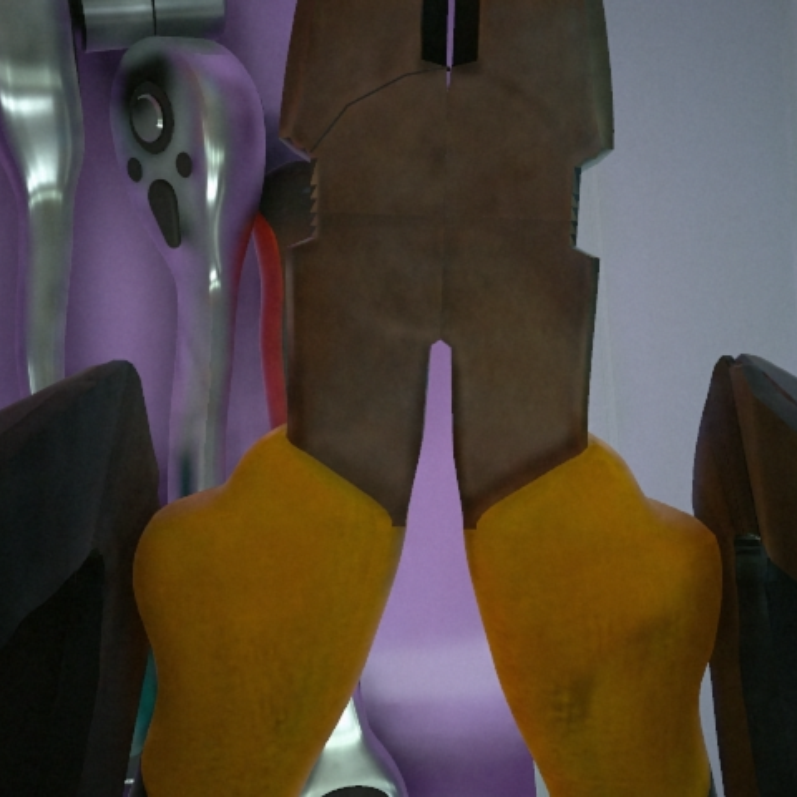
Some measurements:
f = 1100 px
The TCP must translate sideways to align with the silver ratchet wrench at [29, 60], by 6.5 cm left.
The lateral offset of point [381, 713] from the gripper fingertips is 1.4 cm left.
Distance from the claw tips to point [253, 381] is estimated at 13.1 cm.
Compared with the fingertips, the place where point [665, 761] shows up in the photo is lower.
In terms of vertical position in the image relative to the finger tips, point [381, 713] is further down.
